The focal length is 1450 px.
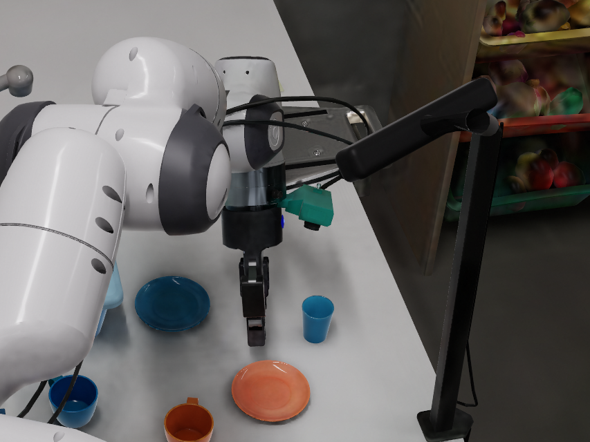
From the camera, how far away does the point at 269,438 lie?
175.6 cm

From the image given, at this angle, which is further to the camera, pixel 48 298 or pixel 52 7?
pixel 52 7

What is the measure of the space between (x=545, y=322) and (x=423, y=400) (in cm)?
106.6

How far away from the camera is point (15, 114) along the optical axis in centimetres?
128.9

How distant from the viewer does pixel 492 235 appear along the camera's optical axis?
2998 mm

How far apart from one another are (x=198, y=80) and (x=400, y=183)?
1626 millimetres

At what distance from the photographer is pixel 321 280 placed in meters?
1.954

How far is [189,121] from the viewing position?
127.2 centimetres

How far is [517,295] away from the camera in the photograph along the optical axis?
2877 mm

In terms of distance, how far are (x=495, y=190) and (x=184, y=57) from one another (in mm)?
1661

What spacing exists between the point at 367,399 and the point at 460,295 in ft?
0.858

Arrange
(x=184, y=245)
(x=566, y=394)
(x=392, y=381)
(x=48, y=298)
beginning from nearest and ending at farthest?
(x=48, y=298)
(x=392, y=381)
(x=184, y=245)
(x=566, y=394)

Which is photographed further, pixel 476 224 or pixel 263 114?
pixel 263 114

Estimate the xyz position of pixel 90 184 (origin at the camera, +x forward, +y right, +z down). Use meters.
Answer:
(1.161, -0.164, -0.029)

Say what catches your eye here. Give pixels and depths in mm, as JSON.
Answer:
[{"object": "blue plate", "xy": [182, 296], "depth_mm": 1910}, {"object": "orange plate", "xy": [273, 380], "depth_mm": 1816}, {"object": "small blue cup", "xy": [312, 311], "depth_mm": 1874}, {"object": "orange toy mug", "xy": [189, 420], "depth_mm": 1747}]

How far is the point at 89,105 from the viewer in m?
1.297

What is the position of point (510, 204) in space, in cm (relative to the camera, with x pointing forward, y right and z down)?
(285.4, 42.2, -3.2)

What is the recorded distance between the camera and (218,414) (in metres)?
1.776
